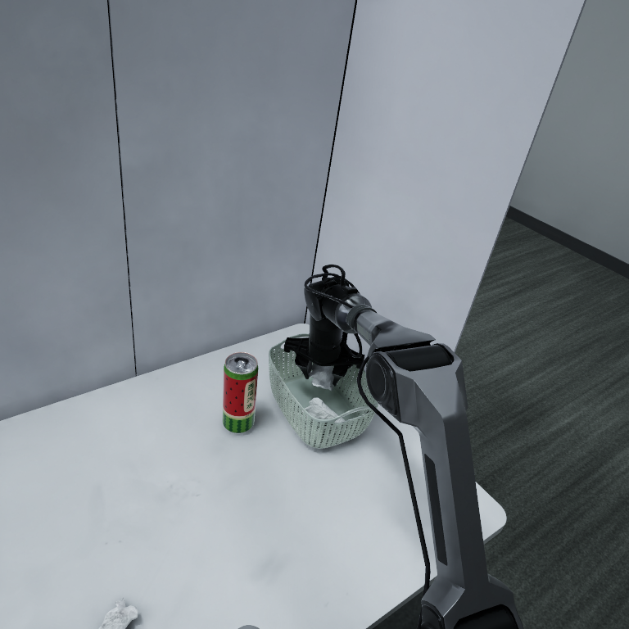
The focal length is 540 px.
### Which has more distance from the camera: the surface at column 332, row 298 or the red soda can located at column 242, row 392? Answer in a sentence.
I'd go with the red soda can located at column 242, row 392.

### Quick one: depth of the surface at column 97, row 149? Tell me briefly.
Around 30.0 inches.

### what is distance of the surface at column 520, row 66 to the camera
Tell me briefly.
Estimated at 26.8 inches.

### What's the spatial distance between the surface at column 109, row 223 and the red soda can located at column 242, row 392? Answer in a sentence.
My estimate is 13.4 inches.

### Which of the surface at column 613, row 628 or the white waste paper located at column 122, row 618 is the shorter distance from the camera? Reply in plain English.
The white waste paper located at column 122, row 618, I think.

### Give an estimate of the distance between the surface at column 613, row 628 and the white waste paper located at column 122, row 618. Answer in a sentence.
The distance is about 57.5 inches.

